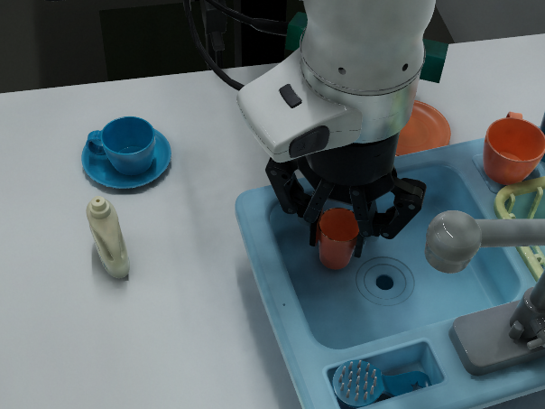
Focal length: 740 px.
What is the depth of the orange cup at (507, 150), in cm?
69.7
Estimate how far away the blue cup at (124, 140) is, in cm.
79.1
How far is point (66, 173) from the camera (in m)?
0.83
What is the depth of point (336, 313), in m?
0.70
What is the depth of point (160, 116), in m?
0.89
